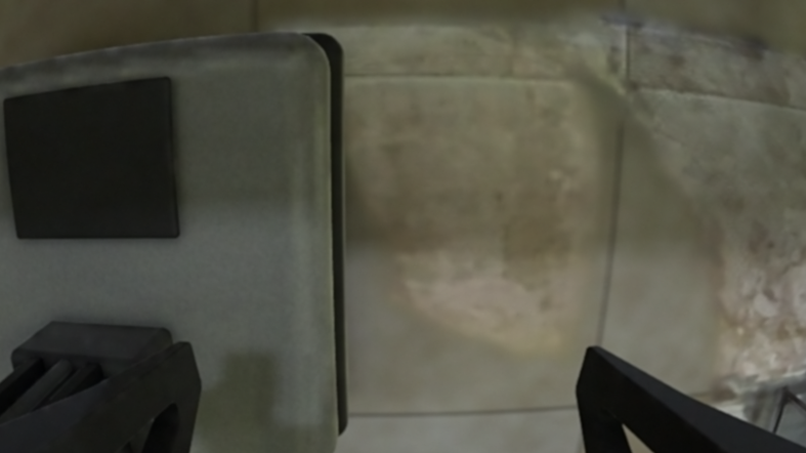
**Question:** How far does the hand have to reach forward to get level with pixel (137, 351)? [m] Roughly is fine.
**Answer:** Pixel (137, 351): 0.25 metres.

**Question:** How far must the end effector move forward until its tips are level with pixel (86, 131)? [m] Roughly is fine.
**Answer:** Estimated 0.34 metres.

**Question:** Robot self-check: advance 0.2 metres in gripper direction; still short of pixel (274, 328)? True or false?
**Answer:** True.

**Question:** Sideways adjustment for pixel (137, 351)? [m] Roughly is fine.
**Answer:** It's 0.23 metres to the left.

**Question:** Would you say pixel (86, 131) is left or right of the gripper?
**Answer:** Left, I think.

